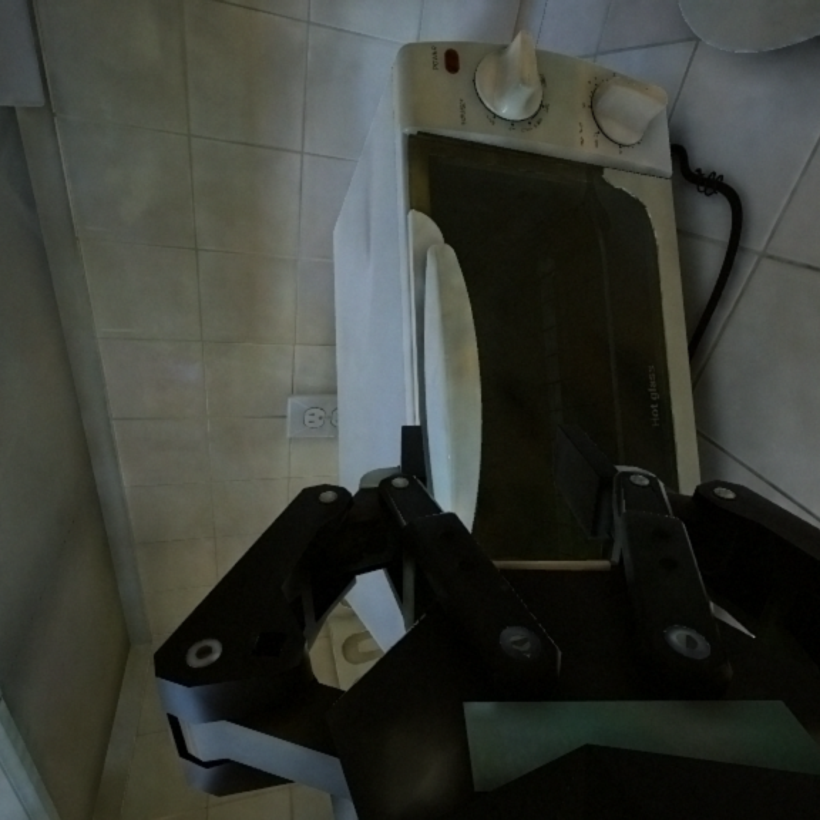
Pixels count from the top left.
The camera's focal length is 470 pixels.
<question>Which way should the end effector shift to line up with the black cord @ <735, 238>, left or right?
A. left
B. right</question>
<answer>B</answer>
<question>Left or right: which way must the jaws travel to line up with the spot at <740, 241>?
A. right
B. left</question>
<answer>A</answer>
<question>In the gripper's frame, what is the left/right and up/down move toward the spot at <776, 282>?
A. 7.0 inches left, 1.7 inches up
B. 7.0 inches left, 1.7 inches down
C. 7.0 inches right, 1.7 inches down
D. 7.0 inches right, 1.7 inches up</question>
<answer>D</answer>
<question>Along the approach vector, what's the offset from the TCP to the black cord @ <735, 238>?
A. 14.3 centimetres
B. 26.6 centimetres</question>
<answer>A</answer>
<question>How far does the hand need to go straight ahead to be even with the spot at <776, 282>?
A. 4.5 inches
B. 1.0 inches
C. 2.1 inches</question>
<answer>A</answer>
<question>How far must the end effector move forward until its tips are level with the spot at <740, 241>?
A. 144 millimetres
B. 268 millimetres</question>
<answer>A</answer>
